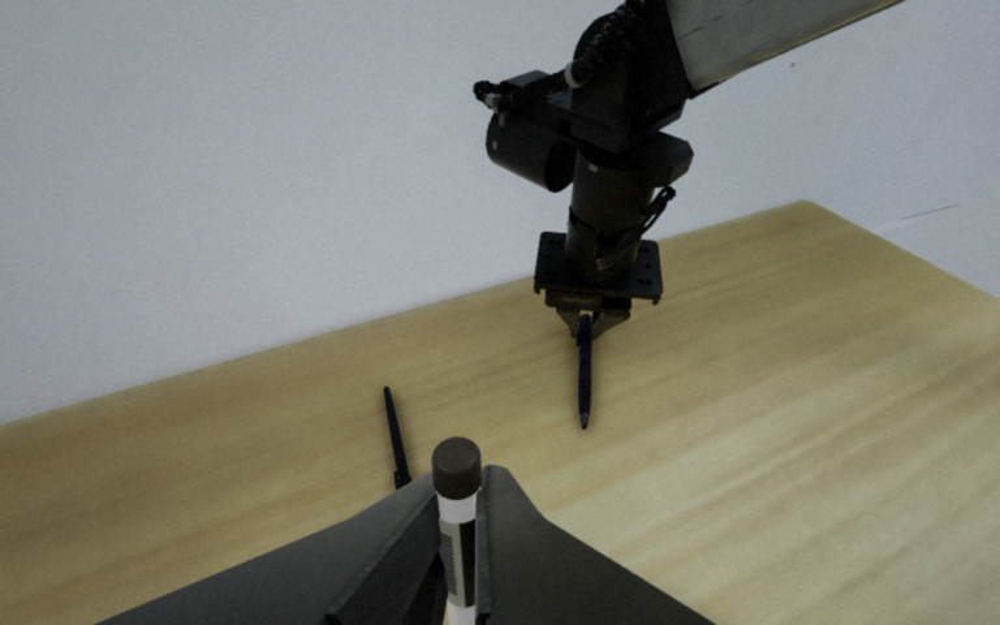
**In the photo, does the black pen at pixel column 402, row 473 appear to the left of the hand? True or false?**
True

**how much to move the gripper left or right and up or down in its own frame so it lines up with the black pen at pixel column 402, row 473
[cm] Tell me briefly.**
Move 6.5 centimetres to the left and 13.5 centimetres down.

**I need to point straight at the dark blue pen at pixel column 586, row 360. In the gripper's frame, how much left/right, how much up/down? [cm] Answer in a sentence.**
It's 8.6 centimetres to the right and 7.8 centimetres down in the gripper's frame.

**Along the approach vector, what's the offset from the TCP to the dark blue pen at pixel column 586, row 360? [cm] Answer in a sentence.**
The remaining forward travel before the fingers are even with the dark blue pen at pixel column 586, row 360 is 31.5 centimetres.

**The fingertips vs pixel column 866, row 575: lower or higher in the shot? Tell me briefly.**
The fingertips are higher in the shot.

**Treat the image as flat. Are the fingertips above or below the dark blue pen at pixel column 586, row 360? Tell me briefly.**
In the image, the fingertips are below the dark blue pen at pixel column 586, row 360.

